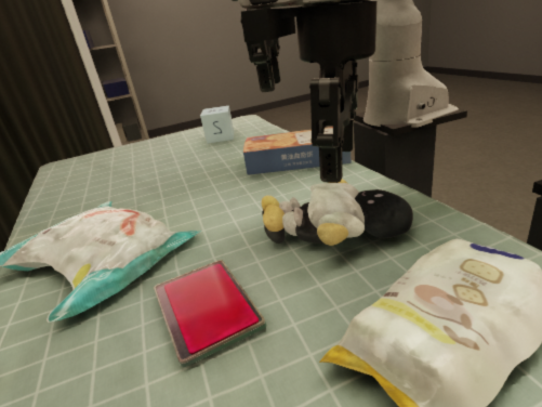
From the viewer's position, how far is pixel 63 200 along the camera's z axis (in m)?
0.714

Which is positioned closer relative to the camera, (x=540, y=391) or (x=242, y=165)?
(x=540, y=391)

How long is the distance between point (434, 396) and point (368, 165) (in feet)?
2.360

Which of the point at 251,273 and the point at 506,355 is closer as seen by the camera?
the point at 506,355

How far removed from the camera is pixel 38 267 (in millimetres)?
505

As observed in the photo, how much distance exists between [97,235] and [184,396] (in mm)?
250

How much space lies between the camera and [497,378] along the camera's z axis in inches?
9.63

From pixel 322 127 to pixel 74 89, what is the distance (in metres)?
1.136

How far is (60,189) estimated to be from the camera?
2.524 ft

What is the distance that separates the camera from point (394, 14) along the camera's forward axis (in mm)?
729

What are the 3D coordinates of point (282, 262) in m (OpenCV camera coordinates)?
(0.015, 0.072, 0.440)

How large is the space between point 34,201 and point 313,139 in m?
0.648

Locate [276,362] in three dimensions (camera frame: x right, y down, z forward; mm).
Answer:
(5, 138, 316)

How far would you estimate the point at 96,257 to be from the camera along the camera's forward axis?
1.426 ft

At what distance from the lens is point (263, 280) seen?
1.361 feet

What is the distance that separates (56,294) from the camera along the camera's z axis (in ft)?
1.474

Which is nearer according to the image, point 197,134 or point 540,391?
point 540,391
